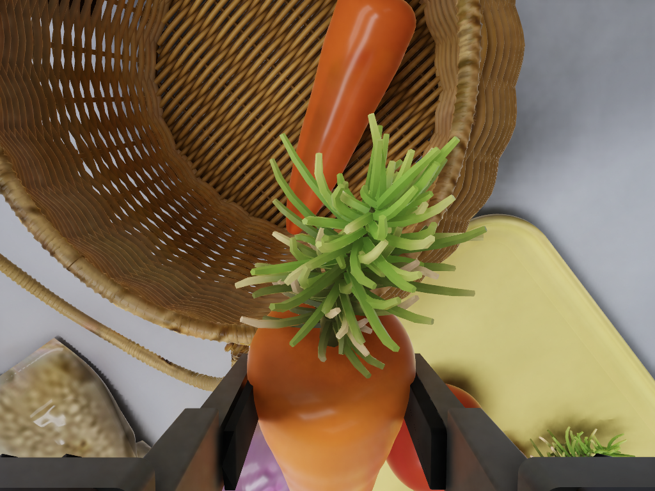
Input: Find the distance between the orange carrot at pixel (320, 350) and the camera. I need it in cm.
Output: 9.6 cm.
Input: Find the distance between the spot at pixel (467, 166) and the camera. I need it in cm.
Output: 17.6 cm.
Input: Find the distance between the spot at pixel (260, 373) and the camera. I need it in cm.
Output: 10.8 cm.
Input: Find the distance between the spot at pixel (192, 44) and the camera. I need it in cm.
Output: 27.9 cm.
Input: Find the distance between the spot at pixel (338, 226) and the camera. I need it in cm.
Output: 8.9 cm.
Input: Find the distance between the spot at pixel (66, 54) and the camera. I need it in cm.
Output: 24.1 cm.
Input: how far apart the orange carrot at pixel (320, 350) and the spot at pixel (66, 54)
I need it in cm.
Output: 23.5 cm.
Input: How much distance lies between the spot at pixel (467, 166) and the spot at pixel (260, 373), point to point (cm)?
Output: 11.5 cm.
